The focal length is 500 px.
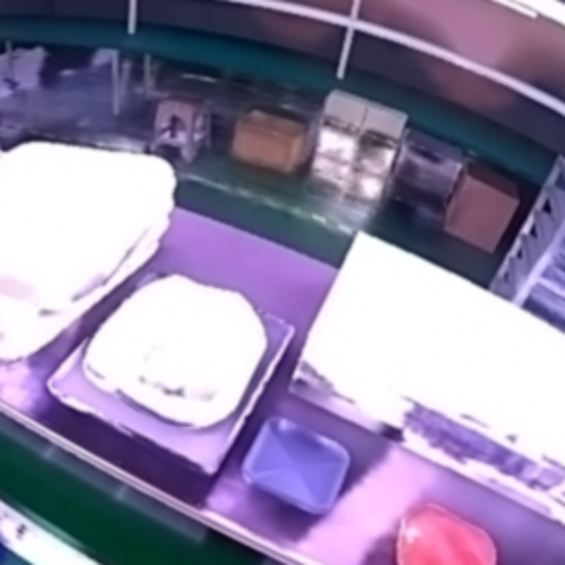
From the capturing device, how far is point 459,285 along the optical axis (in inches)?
26.24

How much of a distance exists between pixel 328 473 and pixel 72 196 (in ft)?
1.437

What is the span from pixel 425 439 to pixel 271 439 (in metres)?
0.184

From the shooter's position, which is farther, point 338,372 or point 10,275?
point 338,372

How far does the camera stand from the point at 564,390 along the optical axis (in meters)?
0.561

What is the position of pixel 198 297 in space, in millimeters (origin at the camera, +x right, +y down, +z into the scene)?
(-97, 17, 574)

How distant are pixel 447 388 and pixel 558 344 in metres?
0.251

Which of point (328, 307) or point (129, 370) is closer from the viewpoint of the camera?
point (129, 370)

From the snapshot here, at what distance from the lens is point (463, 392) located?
19.98 inches

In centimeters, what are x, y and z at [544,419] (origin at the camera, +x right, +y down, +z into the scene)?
(30.9, 14.0, 51.0)

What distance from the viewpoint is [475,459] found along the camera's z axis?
52.4 cm

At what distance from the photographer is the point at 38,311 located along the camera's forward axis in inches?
18.53

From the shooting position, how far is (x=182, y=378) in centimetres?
47.7

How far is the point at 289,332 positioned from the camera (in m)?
0.628

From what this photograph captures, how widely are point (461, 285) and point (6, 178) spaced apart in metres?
0.626

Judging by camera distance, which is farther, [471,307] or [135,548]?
[135,548]

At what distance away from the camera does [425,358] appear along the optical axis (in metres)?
0.532

